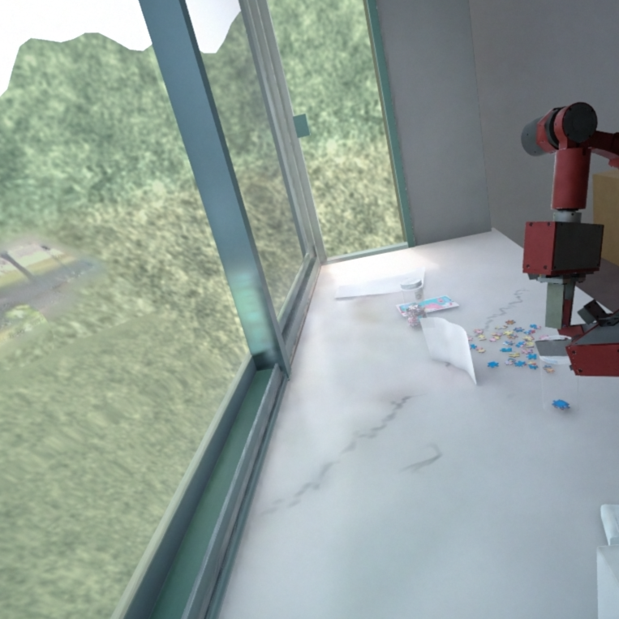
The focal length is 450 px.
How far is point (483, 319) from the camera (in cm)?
111.2
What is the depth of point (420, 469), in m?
0.683
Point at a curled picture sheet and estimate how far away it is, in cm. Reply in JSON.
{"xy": [449, 346], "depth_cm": 93.5}
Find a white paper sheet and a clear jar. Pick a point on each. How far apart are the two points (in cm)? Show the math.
White paper sheet: at (387, 282), depth ~ 152.4 cm
Clear jar: at (414, 302), depth ~ 110.9 cm
Gap in the image plane ~ 7.3 cm
Depth gap = 152.4 - 110.9 = 41.5 cm
Straight-line distance = sqrt(gap in the image plane**2 + depth gap**2) = sqrt(7.3**2 + 41.5**2) = 42.1 cm
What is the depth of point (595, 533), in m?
0.525
